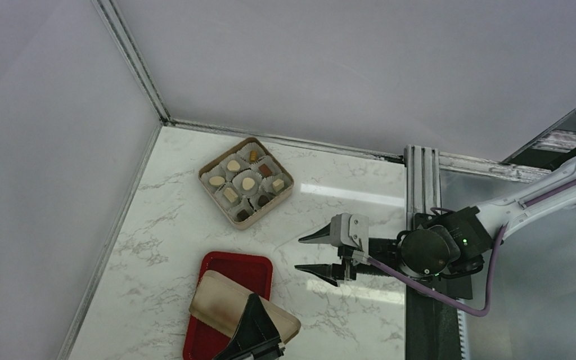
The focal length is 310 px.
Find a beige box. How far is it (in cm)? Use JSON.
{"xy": [284, 194], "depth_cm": 78.4}
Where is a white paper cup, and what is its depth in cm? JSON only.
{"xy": [244, 152], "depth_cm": 87.3}
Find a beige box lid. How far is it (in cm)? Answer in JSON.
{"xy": [214, 292], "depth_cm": 56.4}
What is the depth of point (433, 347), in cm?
68.7
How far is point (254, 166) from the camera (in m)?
0.85
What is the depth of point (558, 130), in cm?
94.9
